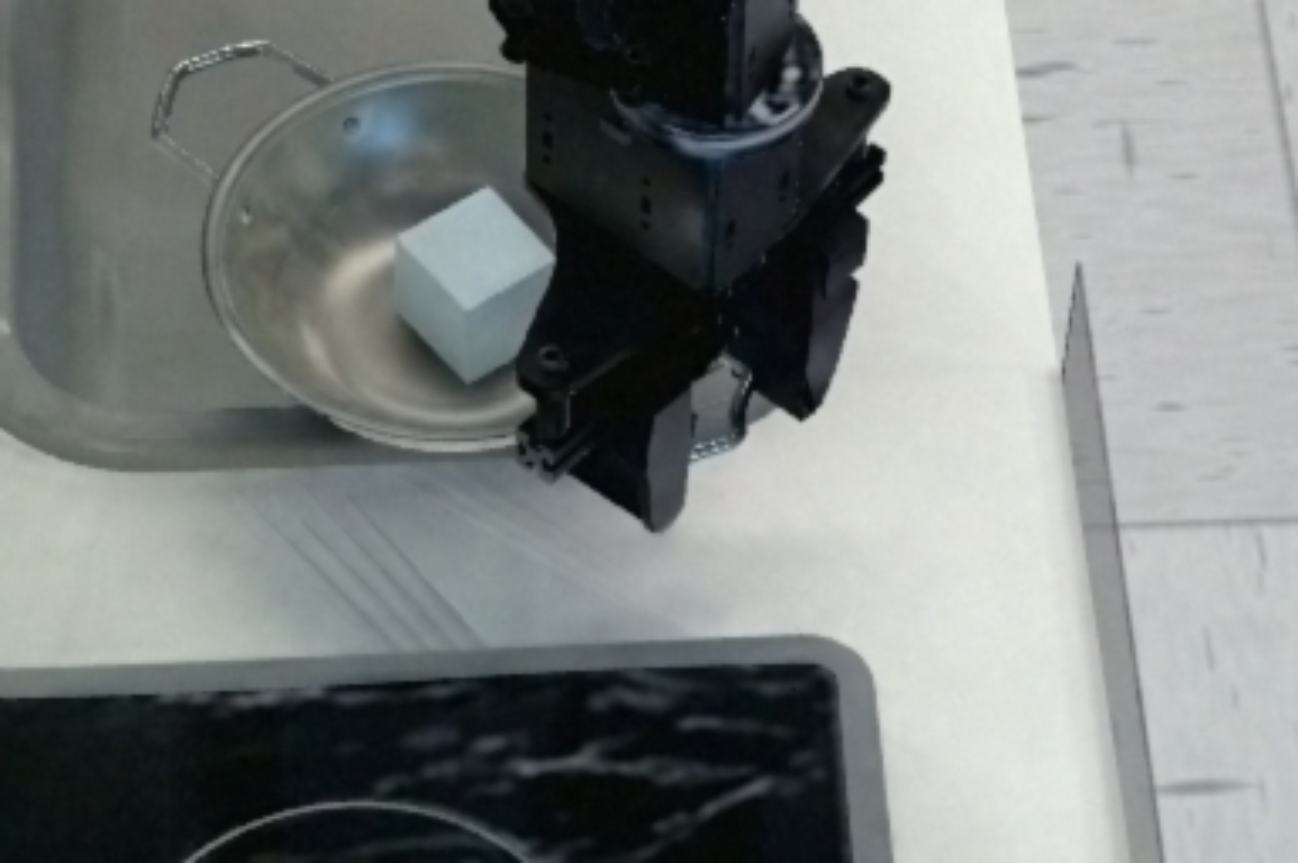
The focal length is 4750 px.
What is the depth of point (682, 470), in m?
0.90
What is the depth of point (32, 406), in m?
0.97
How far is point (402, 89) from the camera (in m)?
0.97
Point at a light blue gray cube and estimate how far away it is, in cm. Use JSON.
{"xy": [466, 315], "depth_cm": 94.3}
